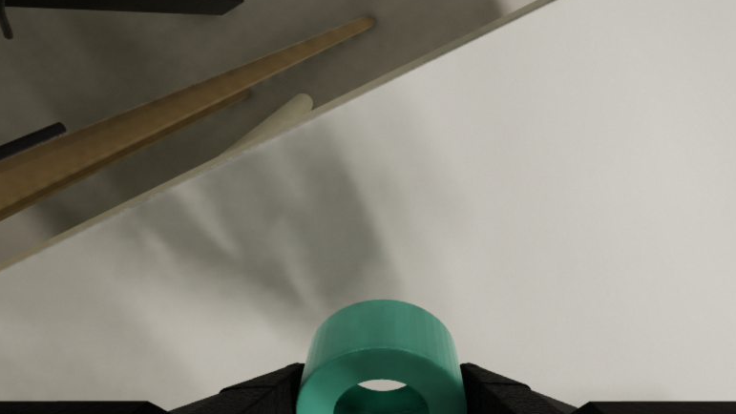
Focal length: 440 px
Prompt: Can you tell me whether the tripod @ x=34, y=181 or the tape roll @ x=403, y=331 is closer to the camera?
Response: Of the tripod @ x=34, y=181 and the tape roll @ x=403, y=331, the shallower in depth is the tape roll.

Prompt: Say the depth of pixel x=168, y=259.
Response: Relative to the camera, pixel x=168, y=259 sits at a depth of 6.2 inches.

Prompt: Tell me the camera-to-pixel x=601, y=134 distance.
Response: The camera is separated from pixel x=601, y=134 by 5.2 inches.

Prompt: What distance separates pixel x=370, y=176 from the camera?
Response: The camera is separated from pixel x=370, y=176 by 5.5 inches.

